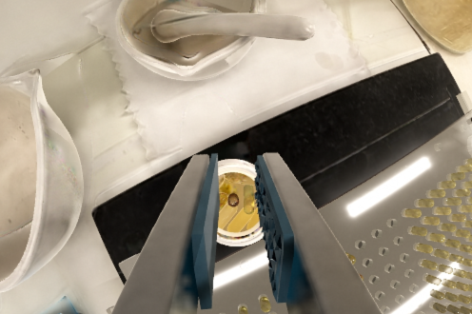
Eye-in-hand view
| the large white mortar seen at x=7, y=162 along-axis offset from the gripper tips | 104 millimeters. |
| sideways move to the white pestle seen at x=165, y=24 | Left by 59 millimeters. |
| jaw alignment to pixel x=312, y=126 | Right by 65 millimeters and up by 1 millimeter. |
| the large white mortar seen at x=7, y=162 L/R of the fingertips | Left. |
| end effector centering move for pixel x=55, y=296 | Left by 190 millimeters and down by 153 millimeters. |
| pixel x=23, y=16 left-right relation to gripper | Left. |
